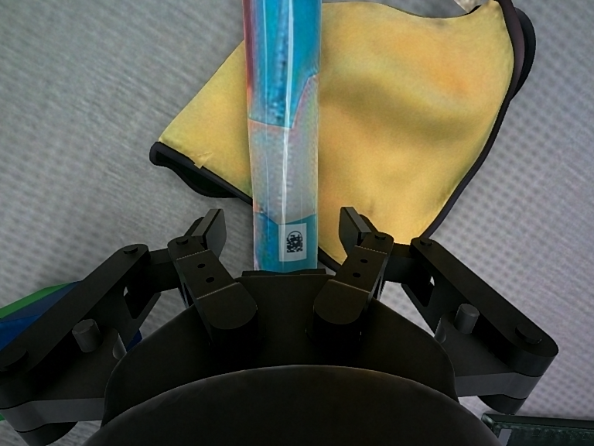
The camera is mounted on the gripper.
(1) Which lies at a shorter distance from the camera: point column 566, row 144 or point column 27, row 96?
Solution: It's point column 27, row 96.
(2) Taking depth into account, what's the distance between point column 118, row 258 and point column 146, row 124?
Solution: roughly 134 mm
(3) Depth to point column 146, row 124, please.
Solution: Approximately 185 mm.
(4) please estimate depth for point column 575, row 88
Solution: 201 mm or so.
(5) Report the point-to-point distance between point column 566, row 144 and point column 207, row 84.
Solution: Just about 293 mm.
(6) Please report the distance between the lens and point column 207, row 84.
Solution: I'd estimate 153 mm.
(7) depth from camera for point column 333, row 235
Solution: That's 200 mm.
